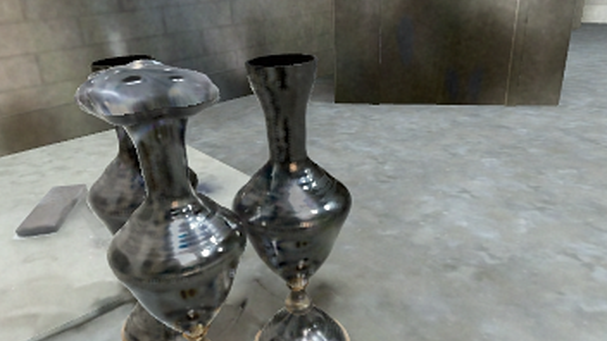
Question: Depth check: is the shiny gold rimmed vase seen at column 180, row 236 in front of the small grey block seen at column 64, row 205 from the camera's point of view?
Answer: yes

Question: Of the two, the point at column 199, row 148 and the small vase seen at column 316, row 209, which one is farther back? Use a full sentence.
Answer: Comparing the small vase seen at column 316, row 209 and the point at column 199, row 148, the more distant object is the point at column 199, row 148.

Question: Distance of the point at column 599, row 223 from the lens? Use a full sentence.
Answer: The range from the camera to the point at column 599, row 223 is 71.6 cm.

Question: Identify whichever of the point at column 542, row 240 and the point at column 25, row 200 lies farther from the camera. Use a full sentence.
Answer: When the point at column 542, row 240 and the point at column 25, row 200 are compared by camera distance, the farther is the point at column 25, row 200.

